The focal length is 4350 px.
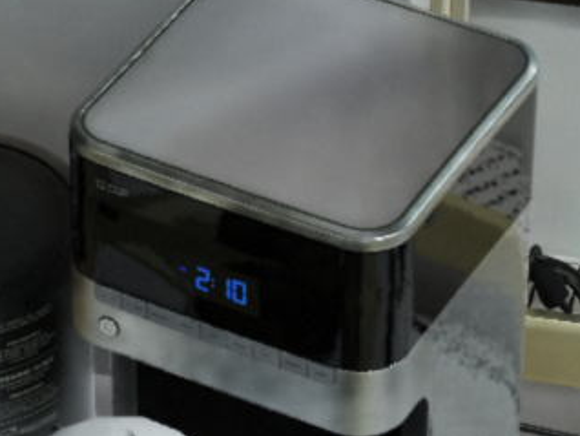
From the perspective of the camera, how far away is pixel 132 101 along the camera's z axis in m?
2.305

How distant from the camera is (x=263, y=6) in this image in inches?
93.39

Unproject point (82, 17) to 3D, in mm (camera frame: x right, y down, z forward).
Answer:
(-123, -119, 2582)

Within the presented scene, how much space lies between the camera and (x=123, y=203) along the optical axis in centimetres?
228.4

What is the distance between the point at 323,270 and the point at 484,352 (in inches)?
7.39

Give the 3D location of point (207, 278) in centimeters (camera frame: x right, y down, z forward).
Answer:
(-4.4, 3.2, 228.3)

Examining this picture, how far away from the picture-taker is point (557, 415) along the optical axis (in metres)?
2.850

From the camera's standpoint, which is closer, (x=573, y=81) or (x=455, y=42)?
(x=455, y=42)

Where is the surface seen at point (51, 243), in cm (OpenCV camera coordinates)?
(-13.8, 1.5, 252.4)

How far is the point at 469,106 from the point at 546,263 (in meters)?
0.419

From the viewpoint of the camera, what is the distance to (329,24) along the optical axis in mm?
2360

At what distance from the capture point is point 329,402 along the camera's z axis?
229.2 centimetres

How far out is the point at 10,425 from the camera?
254.7 centimetres

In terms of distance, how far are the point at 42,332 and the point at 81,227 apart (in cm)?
21.7

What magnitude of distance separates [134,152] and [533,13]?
45.4 centimetres

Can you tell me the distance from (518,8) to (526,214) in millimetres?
295

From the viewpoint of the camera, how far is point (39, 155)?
2.583 m

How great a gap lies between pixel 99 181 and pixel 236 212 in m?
0.083

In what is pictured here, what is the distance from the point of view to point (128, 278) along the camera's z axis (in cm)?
231.4
